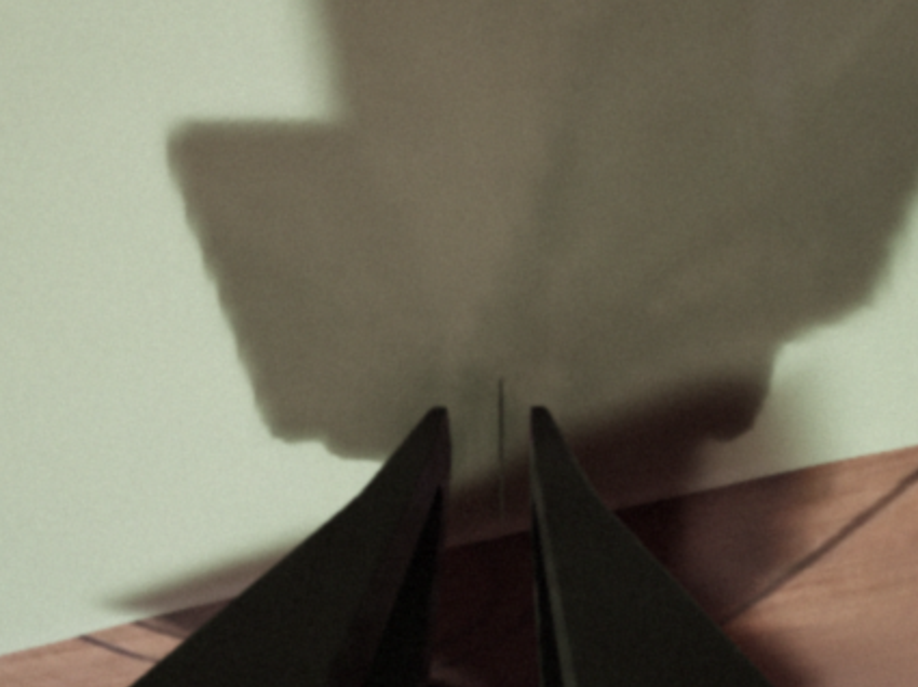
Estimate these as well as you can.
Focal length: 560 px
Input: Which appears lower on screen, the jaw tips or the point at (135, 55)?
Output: The jaw tips are lower in the picture.
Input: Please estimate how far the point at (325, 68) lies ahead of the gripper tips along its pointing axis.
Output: 0.6 cm forward.
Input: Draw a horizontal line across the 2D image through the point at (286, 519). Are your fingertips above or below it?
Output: The fingertips appear above the point at (286, 519) in the 2D image.
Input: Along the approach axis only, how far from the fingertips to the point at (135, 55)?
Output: 0.6 cm from the fingertips.
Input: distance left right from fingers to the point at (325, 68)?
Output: That's 2.2 cm left.
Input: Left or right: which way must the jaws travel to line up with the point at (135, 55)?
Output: I'd say left.
